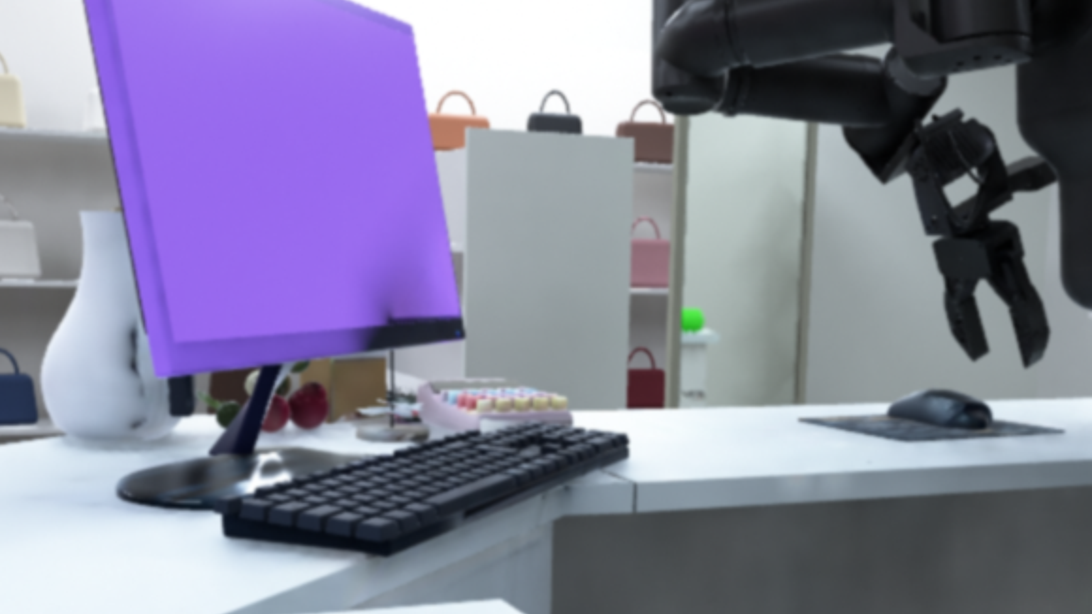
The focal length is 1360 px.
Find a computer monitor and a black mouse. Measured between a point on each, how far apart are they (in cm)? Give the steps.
Computer monitor: at (258, 232), depth: about 92.1 cm
Black mouse: at (955, 405), depth: about 146.0 cm
Difference in the image plane: about 63.5 cm
Depth difference = 146.0 - 92.1 = 53.9 cm
Total distance = sqrt(difference in the image plane^2 + depth difference^2) = sqrt(63.5^2 + 53.9^2) = 83.3 cm
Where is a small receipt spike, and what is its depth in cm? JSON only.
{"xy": [392, 432], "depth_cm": 127.0}
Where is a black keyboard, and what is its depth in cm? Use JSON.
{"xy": [324, 507], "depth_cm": 81.0}
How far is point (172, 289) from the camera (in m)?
0.82
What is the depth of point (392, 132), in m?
1.14
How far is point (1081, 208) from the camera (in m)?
1.31
